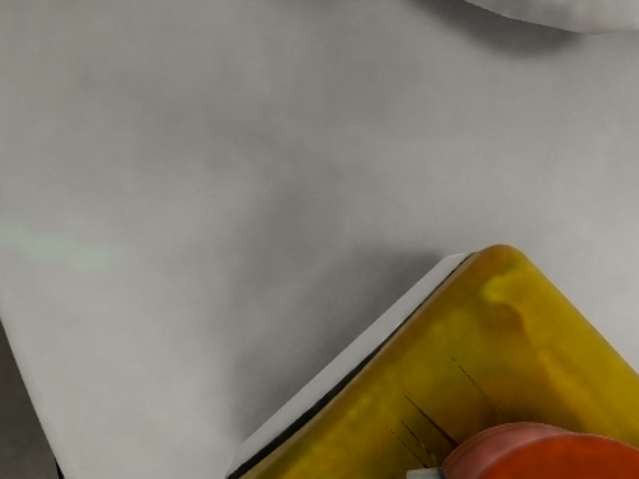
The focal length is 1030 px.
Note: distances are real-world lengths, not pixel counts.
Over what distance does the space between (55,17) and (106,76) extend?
0.020 m

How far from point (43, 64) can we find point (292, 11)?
0.210 ft

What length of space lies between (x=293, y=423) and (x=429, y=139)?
9.3cm

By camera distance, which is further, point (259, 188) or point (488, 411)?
point (259, 188)

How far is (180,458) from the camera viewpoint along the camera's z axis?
252mm

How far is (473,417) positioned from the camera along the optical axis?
177 millimetres

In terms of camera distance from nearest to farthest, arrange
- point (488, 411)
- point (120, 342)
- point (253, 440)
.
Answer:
point (488, 411) < point (253, 440) < point (120, 342)

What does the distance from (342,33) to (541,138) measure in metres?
0.057

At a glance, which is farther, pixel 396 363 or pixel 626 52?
pixel 626 52

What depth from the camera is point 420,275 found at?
256 millimetres

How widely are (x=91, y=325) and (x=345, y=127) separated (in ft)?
0.263

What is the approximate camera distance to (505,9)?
233mm

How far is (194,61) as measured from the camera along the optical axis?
0.261m

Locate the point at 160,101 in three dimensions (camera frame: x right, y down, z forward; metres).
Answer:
(-0.040, -0.034, 0.260)

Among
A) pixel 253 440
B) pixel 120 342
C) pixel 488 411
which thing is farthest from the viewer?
pixel 120 342

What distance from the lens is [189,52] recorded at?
262 mm

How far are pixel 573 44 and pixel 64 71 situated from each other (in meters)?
0.129

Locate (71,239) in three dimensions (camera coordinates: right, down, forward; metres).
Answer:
(-0.062, 0.000, 0.258)

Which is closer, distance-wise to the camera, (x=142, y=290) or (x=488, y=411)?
(x=488, y=411)

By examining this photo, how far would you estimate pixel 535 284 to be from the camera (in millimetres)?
186

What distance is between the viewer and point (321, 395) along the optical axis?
0.200 metres

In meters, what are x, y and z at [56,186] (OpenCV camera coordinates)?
(-0.066, -0.013, 0.259)

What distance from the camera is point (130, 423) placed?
0.253 meters
